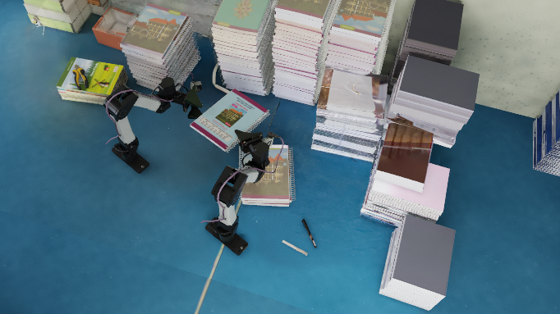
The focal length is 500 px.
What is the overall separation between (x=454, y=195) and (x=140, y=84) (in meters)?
1.679

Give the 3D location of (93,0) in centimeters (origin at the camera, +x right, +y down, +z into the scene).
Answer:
(-106.9, -89.7, 278.4)

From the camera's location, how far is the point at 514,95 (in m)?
2.536

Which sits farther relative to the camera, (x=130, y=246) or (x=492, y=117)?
(x=492, y=117)

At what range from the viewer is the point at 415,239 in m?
2.002

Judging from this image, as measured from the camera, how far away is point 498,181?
7.893 feet

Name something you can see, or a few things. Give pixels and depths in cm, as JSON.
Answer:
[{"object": "green spiral notebook", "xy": [244, 2], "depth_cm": 231.0}]

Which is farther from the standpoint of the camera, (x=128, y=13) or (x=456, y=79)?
(x=128, y=13)

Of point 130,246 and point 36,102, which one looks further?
point 36,102

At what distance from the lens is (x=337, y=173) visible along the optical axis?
2386 mm

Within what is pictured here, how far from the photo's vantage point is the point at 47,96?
2541 millimetres

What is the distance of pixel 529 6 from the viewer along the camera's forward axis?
2119 millimetres

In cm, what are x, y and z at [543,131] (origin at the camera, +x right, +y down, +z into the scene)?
(128.2, -12.5, 243.0)

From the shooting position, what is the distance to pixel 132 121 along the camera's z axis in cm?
248.4

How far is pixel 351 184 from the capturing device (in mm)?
2359

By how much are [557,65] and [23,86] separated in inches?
104.66

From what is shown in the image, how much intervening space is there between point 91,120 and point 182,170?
563 mm

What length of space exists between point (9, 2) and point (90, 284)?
186.8 centimetres
